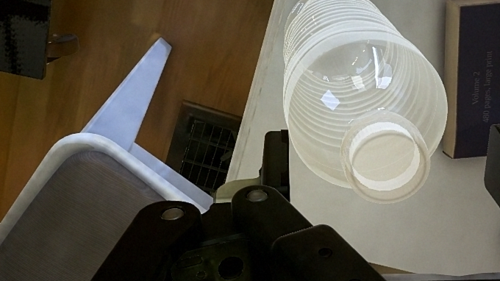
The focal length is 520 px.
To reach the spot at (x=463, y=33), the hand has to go right.
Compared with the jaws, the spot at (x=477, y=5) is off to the right.
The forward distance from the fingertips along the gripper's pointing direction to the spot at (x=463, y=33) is 160 mm.
